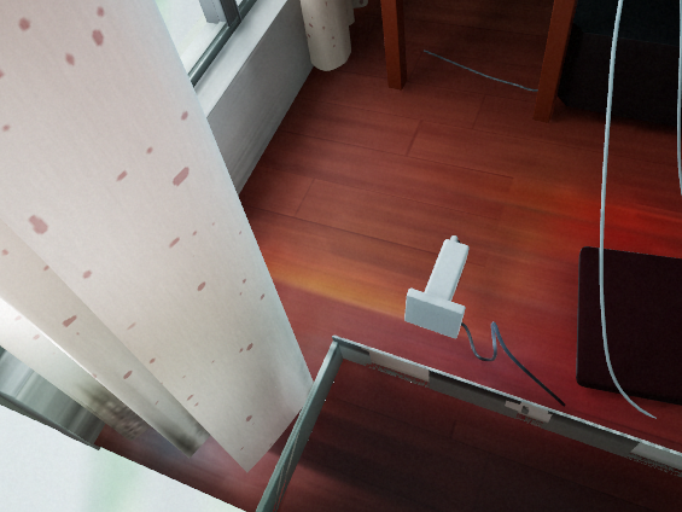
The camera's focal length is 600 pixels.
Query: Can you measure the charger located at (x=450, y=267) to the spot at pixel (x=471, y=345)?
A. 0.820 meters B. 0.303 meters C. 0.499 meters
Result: B
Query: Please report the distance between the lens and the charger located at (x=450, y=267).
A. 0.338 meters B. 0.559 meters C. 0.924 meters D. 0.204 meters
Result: C
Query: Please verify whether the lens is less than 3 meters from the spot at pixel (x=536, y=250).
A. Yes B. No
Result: A
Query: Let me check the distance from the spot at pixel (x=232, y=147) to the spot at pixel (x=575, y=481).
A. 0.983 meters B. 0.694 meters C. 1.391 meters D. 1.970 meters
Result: A
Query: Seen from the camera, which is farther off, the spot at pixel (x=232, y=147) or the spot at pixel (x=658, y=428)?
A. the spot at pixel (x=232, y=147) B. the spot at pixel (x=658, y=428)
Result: A
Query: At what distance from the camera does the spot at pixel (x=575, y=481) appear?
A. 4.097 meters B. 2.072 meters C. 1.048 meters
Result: C
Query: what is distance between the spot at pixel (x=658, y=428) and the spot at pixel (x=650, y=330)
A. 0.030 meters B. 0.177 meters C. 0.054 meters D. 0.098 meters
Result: B
